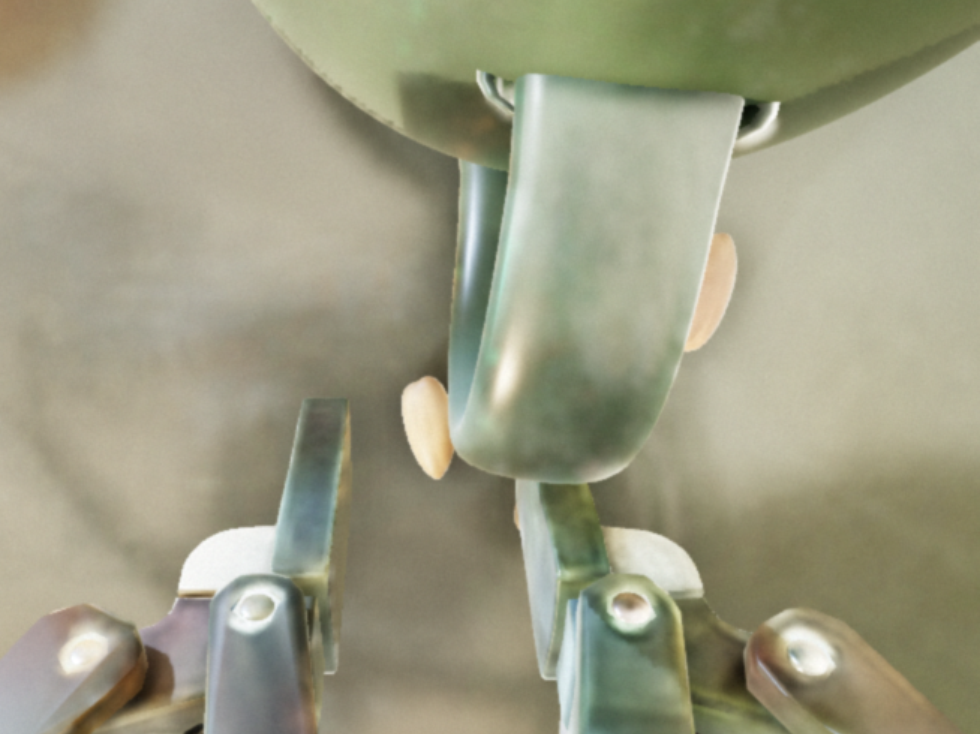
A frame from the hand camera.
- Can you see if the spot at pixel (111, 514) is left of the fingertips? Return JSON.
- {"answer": true}
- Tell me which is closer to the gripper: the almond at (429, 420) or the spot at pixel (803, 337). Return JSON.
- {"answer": "almond at (429, 420)"}
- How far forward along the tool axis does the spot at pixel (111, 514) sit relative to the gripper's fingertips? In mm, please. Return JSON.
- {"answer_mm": 8}
